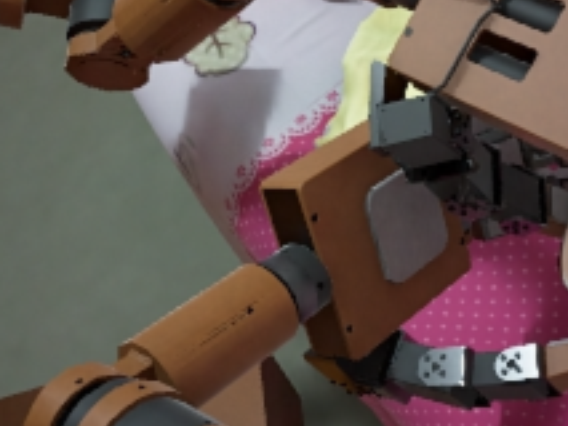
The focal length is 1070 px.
How far does the camera sit from the surface at (238, 336) (millimetres)? Format: JSON
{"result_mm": 559}
depth of the surface at (489, 203)
In millimetres, please. Format: JSON
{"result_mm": 602}
How far is the surface at (305, 161) from where the picture was taken (millimetres)? Format: JSON
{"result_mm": 632}
What's the depth of the surface at (268, 97) in this frame (millimetres)? Format: JSON
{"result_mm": 1079}
